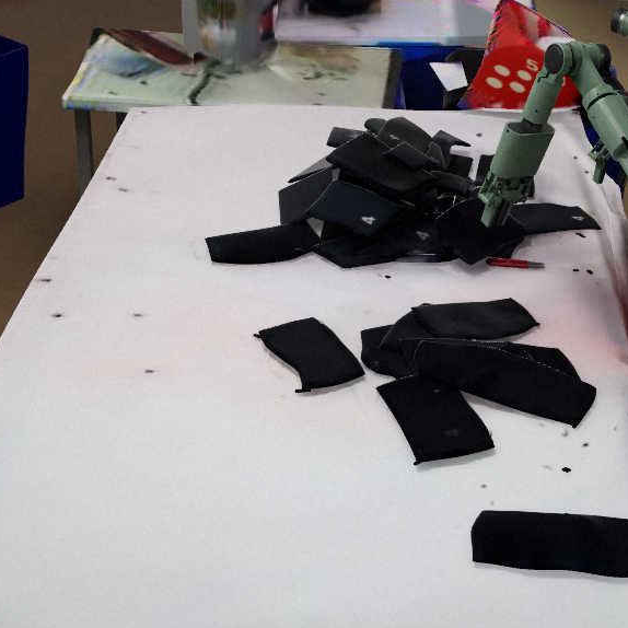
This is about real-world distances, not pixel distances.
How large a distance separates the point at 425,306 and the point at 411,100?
5.756 feet

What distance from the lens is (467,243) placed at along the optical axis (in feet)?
8.769

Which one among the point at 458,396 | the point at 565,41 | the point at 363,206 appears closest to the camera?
the point at 458,396

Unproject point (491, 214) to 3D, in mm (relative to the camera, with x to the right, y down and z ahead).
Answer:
(325, -181, 2355)

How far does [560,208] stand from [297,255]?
64.1 centimetres

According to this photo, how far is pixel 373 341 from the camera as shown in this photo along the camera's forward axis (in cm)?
240.5

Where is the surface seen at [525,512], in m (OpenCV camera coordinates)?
(0.321, 0.301, 1.990)

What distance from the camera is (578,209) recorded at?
2917mm

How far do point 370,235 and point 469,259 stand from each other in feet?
0.766

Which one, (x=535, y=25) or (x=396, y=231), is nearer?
(x=396, y=231)

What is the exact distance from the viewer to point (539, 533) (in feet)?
6.392

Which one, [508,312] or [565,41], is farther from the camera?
[565,41]

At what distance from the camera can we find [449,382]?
2.271 metres

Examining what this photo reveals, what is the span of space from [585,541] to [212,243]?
111.3 centimetres

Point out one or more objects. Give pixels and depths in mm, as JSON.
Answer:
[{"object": "grey box", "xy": [213, 20], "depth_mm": 3660}]

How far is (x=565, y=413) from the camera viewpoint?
87.49 inches

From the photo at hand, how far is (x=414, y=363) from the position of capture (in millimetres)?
2321

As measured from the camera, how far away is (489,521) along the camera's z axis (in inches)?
77.68
